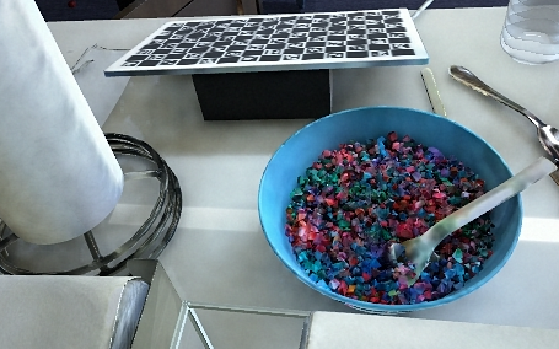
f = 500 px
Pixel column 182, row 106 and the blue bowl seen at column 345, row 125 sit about 8.1 in from each other.
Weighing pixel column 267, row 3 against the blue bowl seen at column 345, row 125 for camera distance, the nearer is the blue bowl seen at column 345, row 125.
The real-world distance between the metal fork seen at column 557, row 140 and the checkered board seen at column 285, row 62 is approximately 9.6 in.
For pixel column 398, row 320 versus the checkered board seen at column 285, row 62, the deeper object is the checkered board seen at column 285, row 62.
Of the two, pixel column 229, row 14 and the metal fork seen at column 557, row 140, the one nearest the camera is the metal fork seen at column 557, row 140.
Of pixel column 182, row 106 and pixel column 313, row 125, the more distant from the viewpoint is pixel column 182, row 106.
